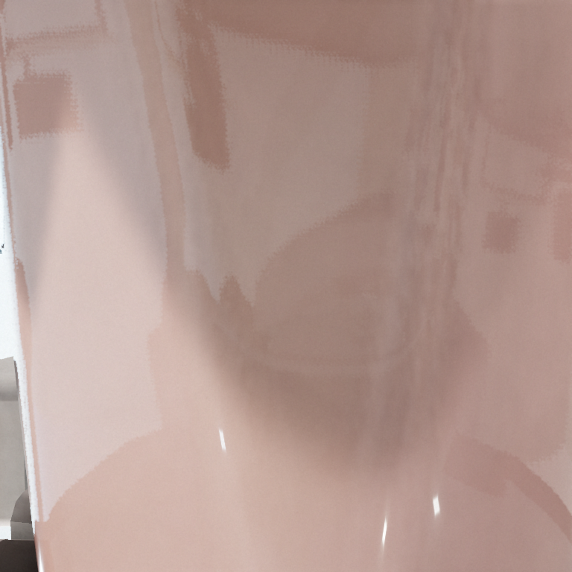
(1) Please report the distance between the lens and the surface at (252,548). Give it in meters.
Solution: The surface at (252,548) sits about 0.047m away.
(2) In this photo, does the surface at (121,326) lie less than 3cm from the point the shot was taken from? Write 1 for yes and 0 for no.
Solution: 0
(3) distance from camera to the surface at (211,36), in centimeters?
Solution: 4.2cm from the camera.
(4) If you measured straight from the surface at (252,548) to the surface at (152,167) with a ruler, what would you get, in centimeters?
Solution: About 3.1cm apart.
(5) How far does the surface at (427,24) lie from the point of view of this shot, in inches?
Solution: It's roughly 1.6in from the lens.
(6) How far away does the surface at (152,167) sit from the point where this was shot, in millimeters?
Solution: It's roughly 45mm from the lens.
